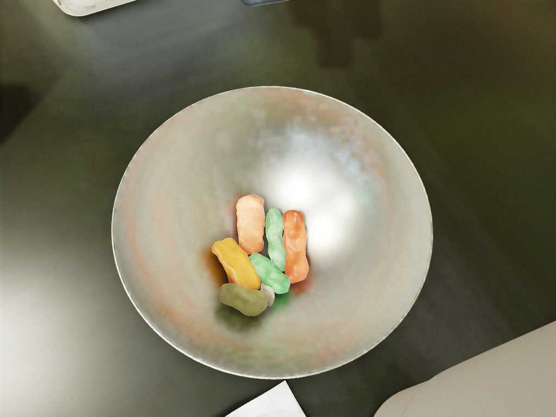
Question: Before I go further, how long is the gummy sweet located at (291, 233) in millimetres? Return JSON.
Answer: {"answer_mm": 37}

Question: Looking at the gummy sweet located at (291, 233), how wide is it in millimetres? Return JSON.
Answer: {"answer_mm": 11}

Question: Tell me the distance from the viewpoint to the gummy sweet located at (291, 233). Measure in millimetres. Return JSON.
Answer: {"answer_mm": 194}

